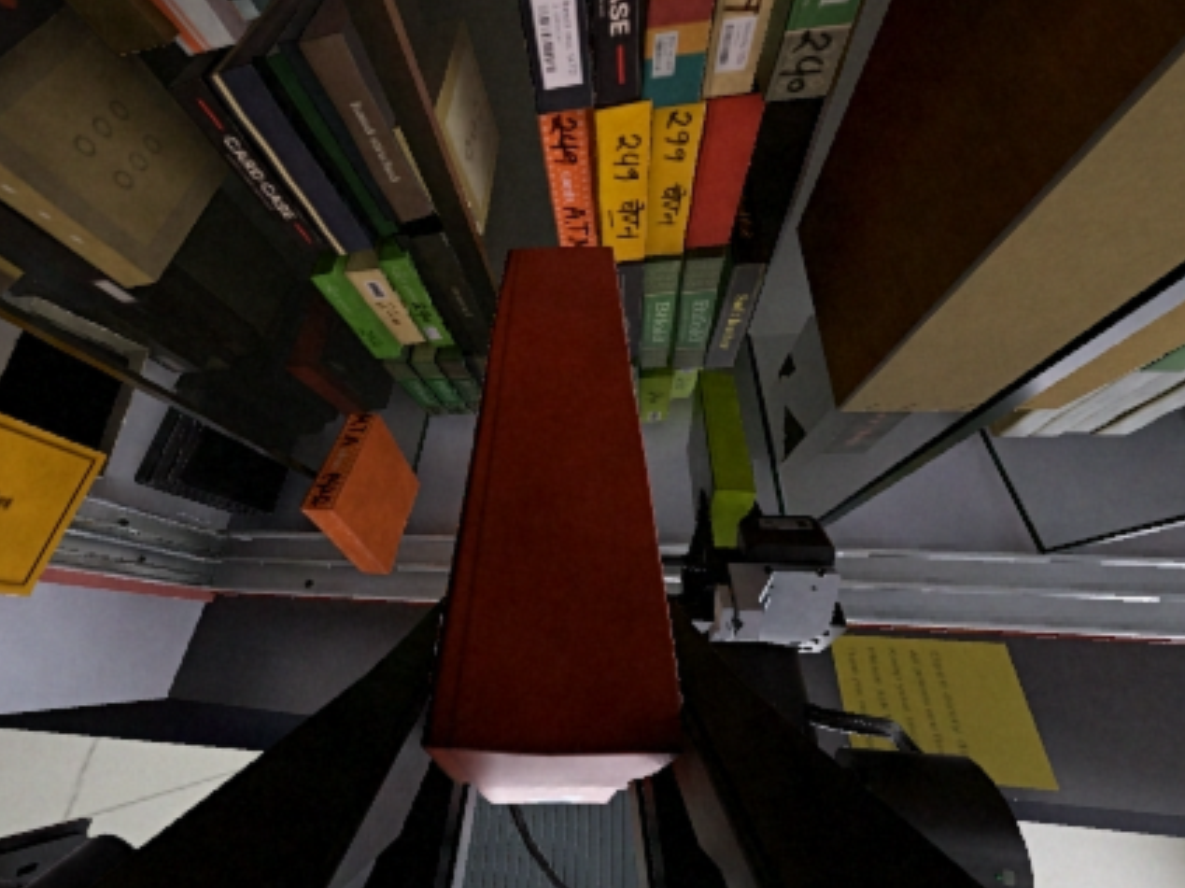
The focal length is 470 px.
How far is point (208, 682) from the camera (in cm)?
50.0
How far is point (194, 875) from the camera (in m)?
0.033
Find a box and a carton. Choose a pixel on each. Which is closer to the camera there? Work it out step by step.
Box: at (533, 642), depth ~ 5.7 cm
Carton: at (1054, 23), depth ~ 17.3 cm
Compare the depths: 5.7 < 17.3
Answer: box
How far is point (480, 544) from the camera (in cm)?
6.7
